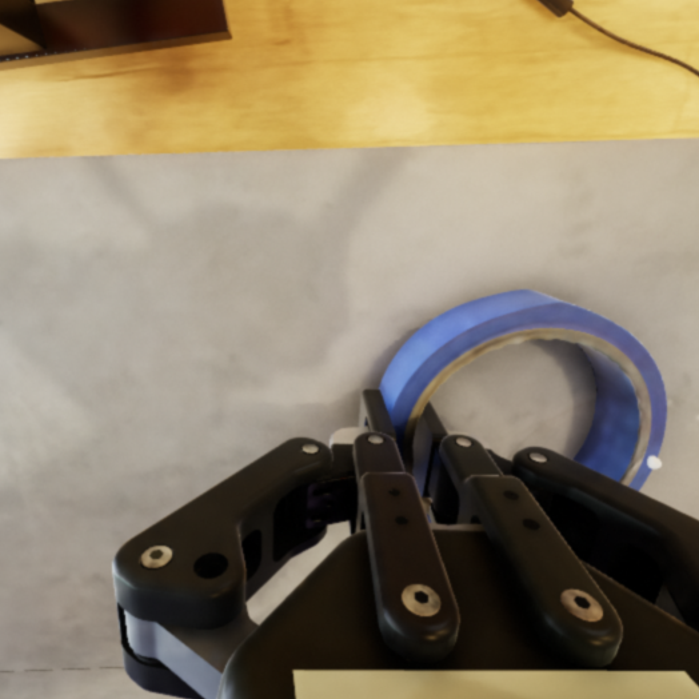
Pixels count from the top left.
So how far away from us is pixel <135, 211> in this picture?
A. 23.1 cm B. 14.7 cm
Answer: B
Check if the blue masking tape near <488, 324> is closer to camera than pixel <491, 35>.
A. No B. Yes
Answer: B
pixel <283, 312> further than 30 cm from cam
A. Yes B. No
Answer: B
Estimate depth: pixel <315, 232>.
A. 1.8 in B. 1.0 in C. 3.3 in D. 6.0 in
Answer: D
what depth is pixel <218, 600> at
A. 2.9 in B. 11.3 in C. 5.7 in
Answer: A
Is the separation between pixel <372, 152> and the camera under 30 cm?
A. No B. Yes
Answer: B
